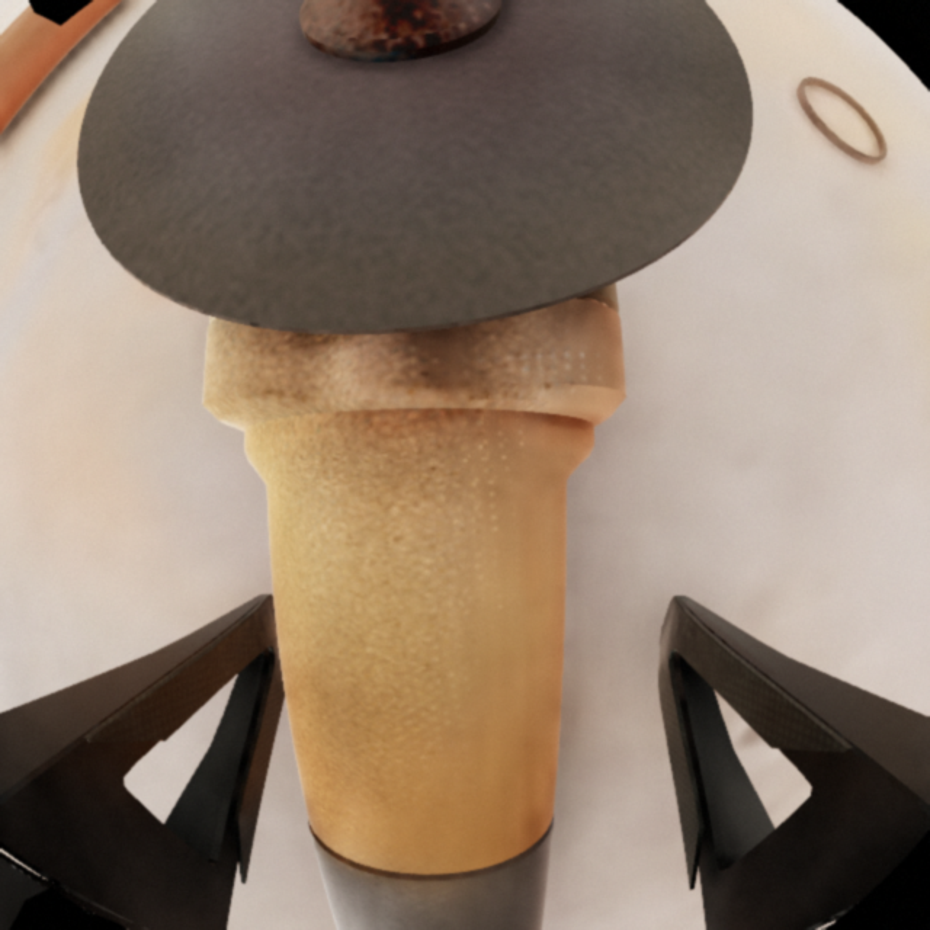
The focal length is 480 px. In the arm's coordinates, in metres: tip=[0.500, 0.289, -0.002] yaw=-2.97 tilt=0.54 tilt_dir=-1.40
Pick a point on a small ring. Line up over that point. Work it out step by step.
Small ring: pixel (837, 143)
Spot straight below the gripper: (470, 607)
Error right in the picture ~ 0.175 m
Error up in the picture ~ 0.191 m
Picture right, in the arm's axes = (cos(yaw), sin(yaw)) = (cos(-2.97), sin(-2.97)) = (-0.985, -0.171)
Picture up, in the arm's axes = (-sin(yaw), cos(yaw)) = (0.171, -0.985)
Move = error right * picture right + error up * picture up = 0.175 * (-0.985, -0.171) + 0.191 * (0.171, -0.985) = (-0.140, -0.218) m
Goal = tip + move = (0.500, 0.289) + (-0.140, -0.218) = (0.360, 0.071) m
Length of the move = sqrt((-0.140)**2 + (-0.218)**2) = 0.259 m
Lined up before the move (within 0.02 m)? 0.259 >= 0.02, so no
